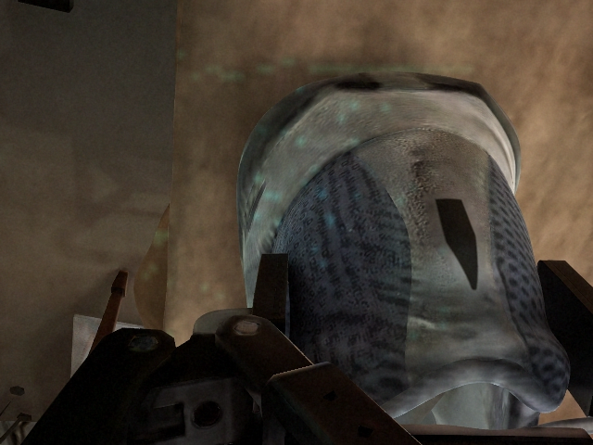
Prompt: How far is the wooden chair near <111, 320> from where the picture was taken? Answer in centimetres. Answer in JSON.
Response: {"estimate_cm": 124.9}

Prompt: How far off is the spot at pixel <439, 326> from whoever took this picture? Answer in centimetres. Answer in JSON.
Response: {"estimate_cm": 12.5}

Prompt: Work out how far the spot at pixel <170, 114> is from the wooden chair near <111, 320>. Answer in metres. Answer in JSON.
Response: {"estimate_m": 0.429}

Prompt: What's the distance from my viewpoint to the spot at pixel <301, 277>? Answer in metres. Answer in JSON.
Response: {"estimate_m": 0.152}

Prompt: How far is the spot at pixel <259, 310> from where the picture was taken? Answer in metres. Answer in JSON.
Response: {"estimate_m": 0.131}

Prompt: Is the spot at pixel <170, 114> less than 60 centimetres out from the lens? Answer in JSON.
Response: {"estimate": false}

